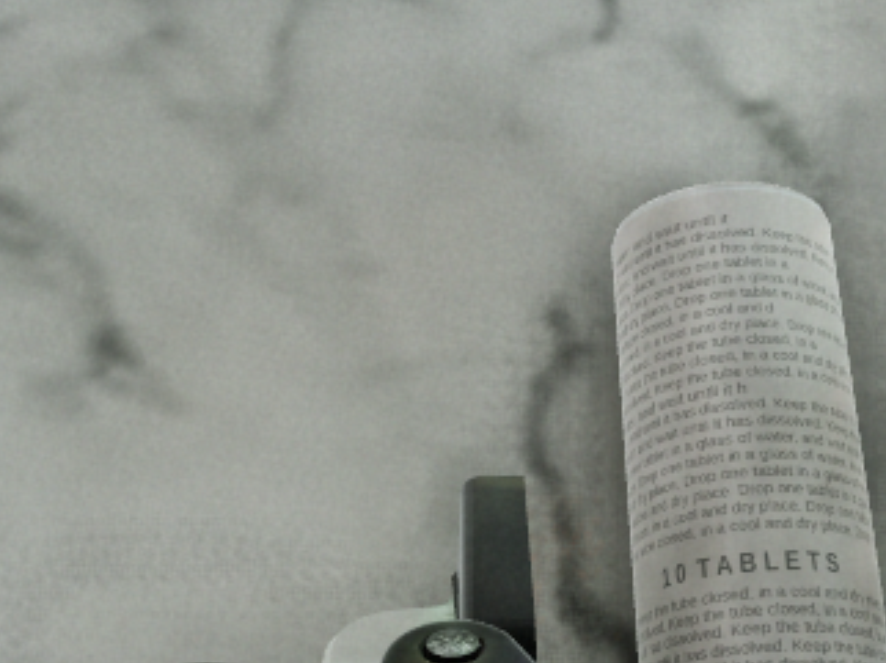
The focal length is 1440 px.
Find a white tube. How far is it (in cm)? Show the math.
Position in the image: (758, 334)
Endpoints: (627, 501), (863, 468)
Apparent size = sqrt((863 - 627)**2 + (501 - 468)**2) = 238 px
Real size ~ 2.8 cm
Distance from the camera = focal length * real size / apparent size = 1440 * 2.8 / 238 = 16.9 cm
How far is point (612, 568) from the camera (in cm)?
18.7
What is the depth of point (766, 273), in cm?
17.3
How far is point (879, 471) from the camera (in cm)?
19.3
